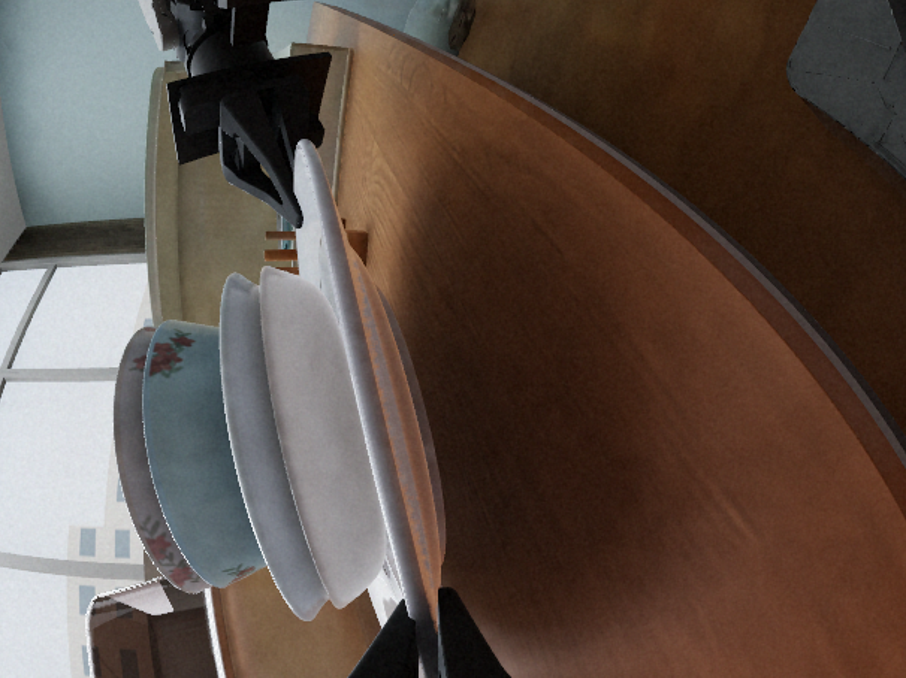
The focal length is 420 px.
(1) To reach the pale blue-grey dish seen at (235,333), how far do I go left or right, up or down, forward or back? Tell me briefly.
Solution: Move 5.7 cm left, 5.2 cm up and 4.7 cm forward.
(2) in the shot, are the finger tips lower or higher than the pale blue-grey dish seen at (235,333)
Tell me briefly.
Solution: The finger tips are lower in the shot.
